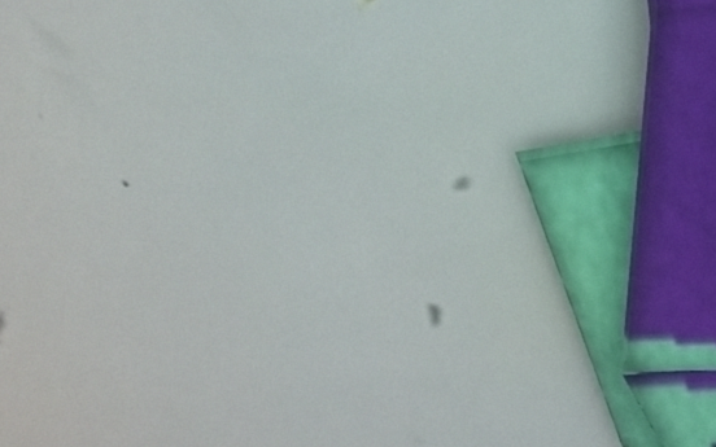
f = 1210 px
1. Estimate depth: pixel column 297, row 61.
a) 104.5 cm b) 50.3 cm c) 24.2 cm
c
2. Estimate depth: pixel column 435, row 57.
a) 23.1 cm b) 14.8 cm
a
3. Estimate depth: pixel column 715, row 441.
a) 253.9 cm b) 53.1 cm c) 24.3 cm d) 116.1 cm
c
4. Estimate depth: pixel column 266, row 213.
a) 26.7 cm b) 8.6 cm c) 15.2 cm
a
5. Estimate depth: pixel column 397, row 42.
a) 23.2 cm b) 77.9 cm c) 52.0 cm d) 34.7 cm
a
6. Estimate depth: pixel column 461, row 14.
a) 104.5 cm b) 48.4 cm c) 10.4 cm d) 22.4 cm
d
